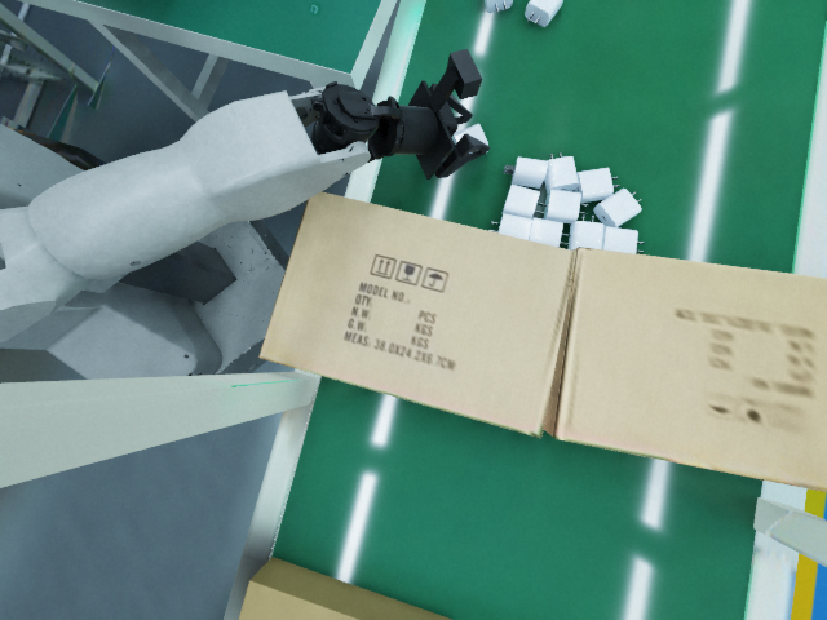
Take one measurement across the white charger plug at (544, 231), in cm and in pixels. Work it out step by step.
Actual size ≈ 5.8 cm
Opposite edges: (531, 229), (569, 236)
Size in the image = √((569 - 531)² + (236 - 229)²) = 39 px
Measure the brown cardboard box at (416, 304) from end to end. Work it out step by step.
Actual size ≈ 37.6 cm
Opposite edges: (285, 268), (559, 345)
Size in the image = √((559 - 285)² + (345 - 268)²) = 285 px
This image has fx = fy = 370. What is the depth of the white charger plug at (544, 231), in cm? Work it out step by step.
Depth = focal length · actual size / size in the image = 370 · 5.8 / 39 = 55.0 cm
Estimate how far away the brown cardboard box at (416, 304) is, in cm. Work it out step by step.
Depth = focal length · actual size / size in the image = 370 · 37.6 / 285 = 48.8 cm
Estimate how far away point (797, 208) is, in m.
0.521
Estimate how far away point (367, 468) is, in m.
0.530
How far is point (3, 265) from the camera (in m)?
0.376
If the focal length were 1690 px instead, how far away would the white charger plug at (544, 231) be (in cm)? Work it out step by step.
Depth = focal length · actual size / size in the image = 1690 · 5.8 / 39 = 251.3 cm
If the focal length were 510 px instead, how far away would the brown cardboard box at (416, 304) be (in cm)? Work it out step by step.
Depth = focal length · actual size / size in the image = 510 · 37.6 / 285 = 67.3 cm
